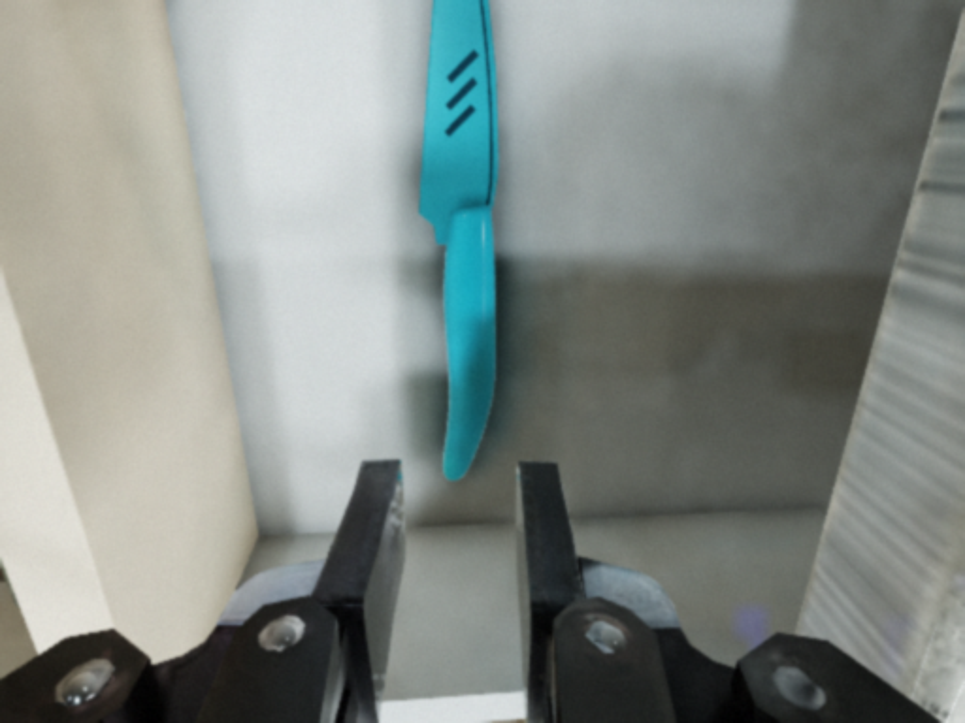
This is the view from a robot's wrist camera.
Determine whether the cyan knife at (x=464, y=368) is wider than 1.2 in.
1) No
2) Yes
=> 1
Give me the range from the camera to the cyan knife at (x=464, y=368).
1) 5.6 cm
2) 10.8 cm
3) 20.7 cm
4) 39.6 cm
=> 3
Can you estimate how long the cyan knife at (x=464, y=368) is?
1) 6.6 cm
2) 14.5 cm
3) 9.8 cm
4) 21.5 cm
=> 3
